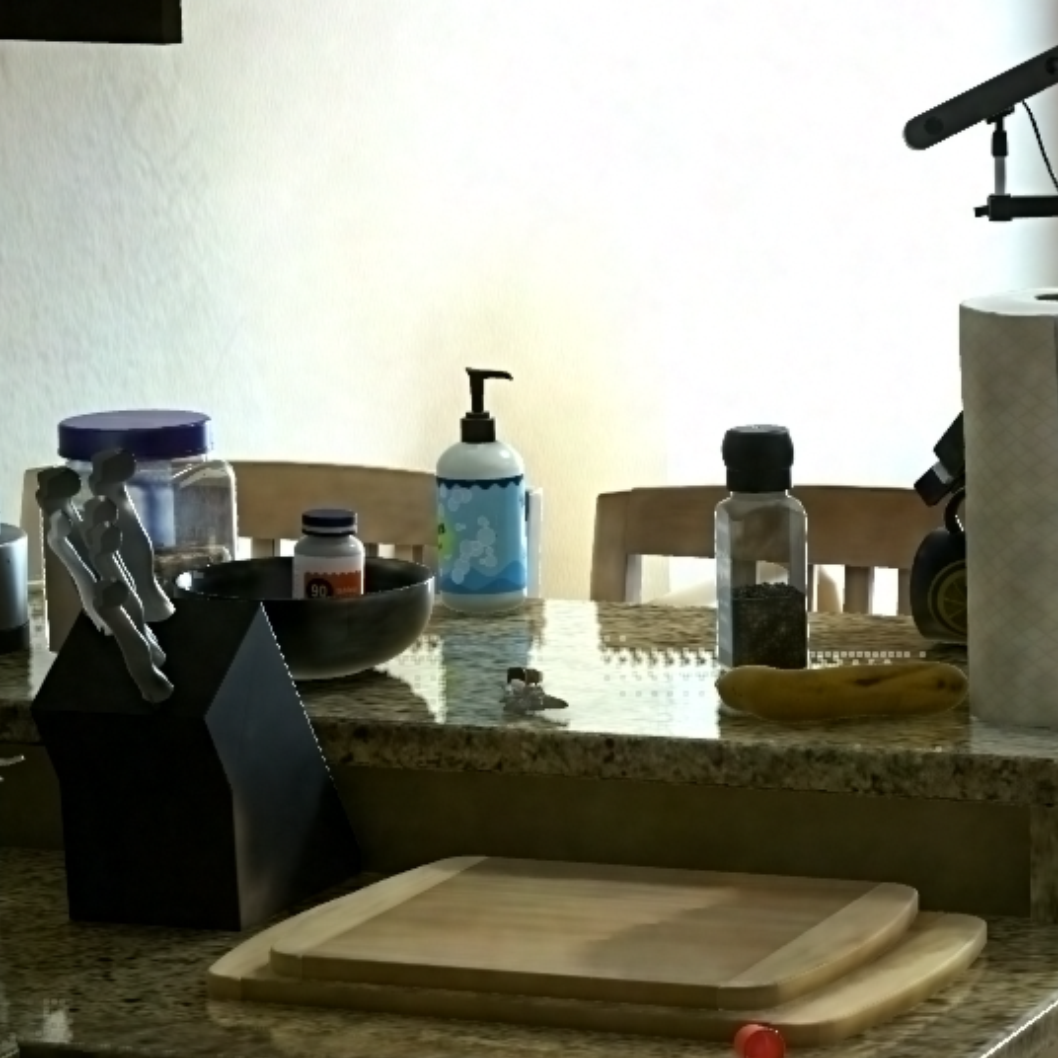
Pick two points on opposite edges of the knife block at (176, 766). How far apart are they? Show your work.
Physical size ≈ 18.1 cm
Edge pixels: (59, 789), (316, 740)
Apparent size = √((316 − 59)² + (789 − 740)²) = 262 px
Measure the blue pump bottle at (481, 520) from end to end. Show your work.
Physical size ≈ 12.8 cm
Edge pixels: (479, 444), (484, 611)
Apparent size = √((484 − 479)² + (611 − 444)²) = 167 px
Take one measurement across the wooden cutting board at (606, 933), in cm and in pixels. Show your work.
Physical size ≈ 38.1 cm
Edge pixels: (309, 914), (884, 952)
Apparent size = √((884 − 309)² + (952 − 914)²) = 576 px
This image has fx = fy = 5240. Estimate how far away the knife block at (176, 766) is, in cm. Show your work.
Depth = focal length × physical size ÷ apparent size = 5240 × 18.1 ÷ 262 = 362.0 cm
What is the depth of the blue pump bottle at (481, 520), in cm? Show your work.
Depth = focal length × physical size ÷ apparent size = 5240 × 12.8 ÷ 167 = 401.6 cm
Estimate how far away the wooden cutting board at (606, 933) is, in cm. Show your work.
Depth = focal length × physical size ÷ apparent size = 5240 × 38.1 ÷ 576 = 346.6 cm
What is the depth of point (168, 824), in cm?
348.6
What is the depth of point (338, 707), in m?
3.658
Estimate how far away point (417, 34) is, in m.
5.150
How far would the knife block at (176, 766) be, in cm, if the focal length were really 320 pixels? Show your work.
Depth = focal length × physical size ÷ apparent size = 320 × 18.1 ÷ 262 = 22.1 cm
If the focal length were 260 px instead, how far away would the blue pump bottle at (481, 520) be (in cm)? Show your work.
Depth = focal length × physical size ÷ apparent size = 260 × 12.8 ÷ 167 = 19.9 cm
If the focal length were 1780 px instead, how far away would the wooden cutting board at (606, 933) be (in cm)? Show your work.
Depth = focal length × physical size ÷ apparent size = 1780 × 38.1 ÷ 576 = 117.7 cm
